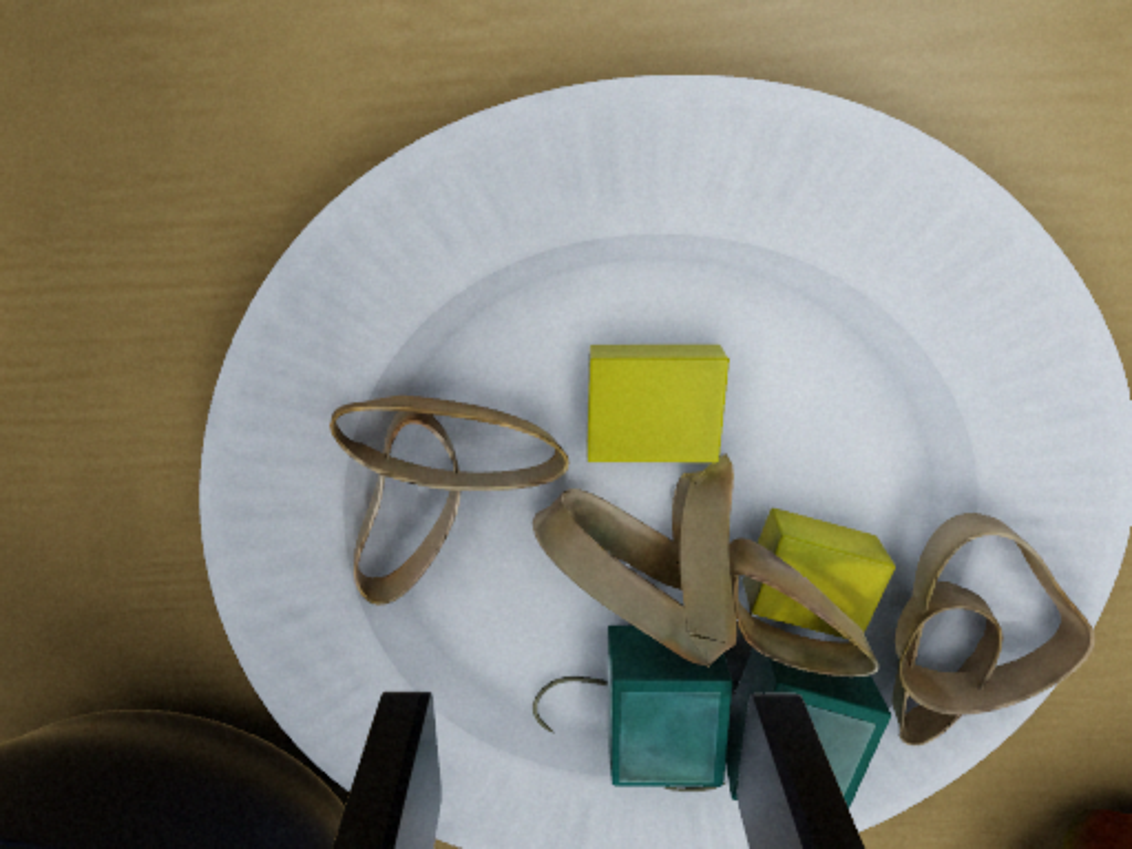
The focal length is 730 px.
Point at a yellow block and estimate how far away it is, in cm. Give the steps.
Position in the image: (646, 418)
Opposite edges: (588, 403), (724, 403)
Span in pixels = 724 - 588 = 136 px
Real span ≈ 3.2 cm
Depth = focal length · real span / span in pixels = 730 · 3.2 / 136 = 17.2 cm
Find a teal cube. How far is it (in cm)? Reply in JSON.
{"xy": [677, 697], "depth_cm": 19.0}
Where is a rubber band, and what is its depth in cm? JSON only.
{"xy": [1029, 679], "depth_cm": 18.1}
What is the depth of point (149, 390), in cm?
18.7
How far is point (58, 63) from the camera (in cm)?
15.8
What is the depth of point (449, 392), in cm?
18.4
